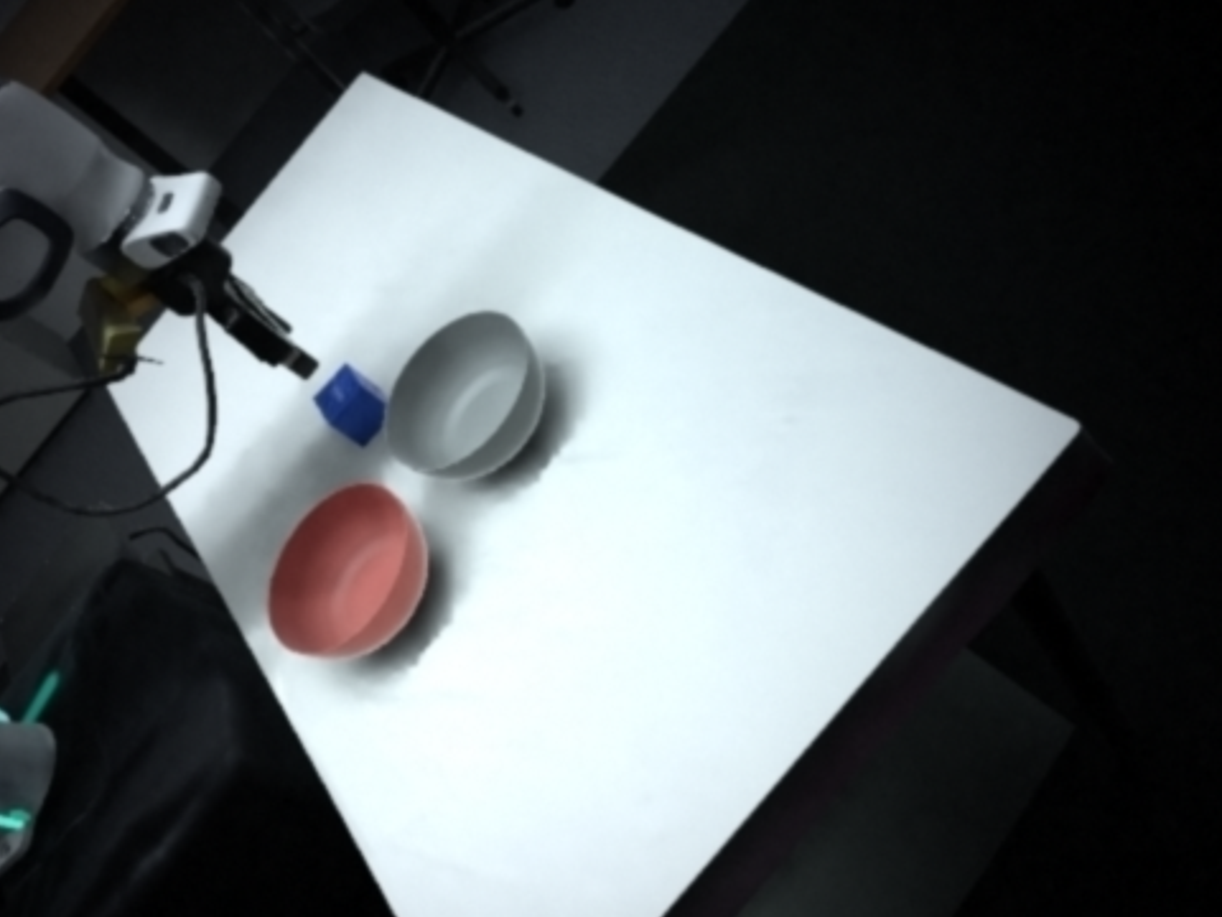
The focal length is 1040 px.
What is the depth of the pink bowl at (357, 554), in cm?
97.8
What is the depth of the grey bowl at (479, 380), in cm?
100.5
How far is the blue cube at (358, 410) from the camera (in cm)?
109.8
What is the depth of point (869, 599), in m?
0.719
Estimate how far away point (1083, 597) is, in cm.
136.0
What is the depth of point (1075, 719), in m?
1.301
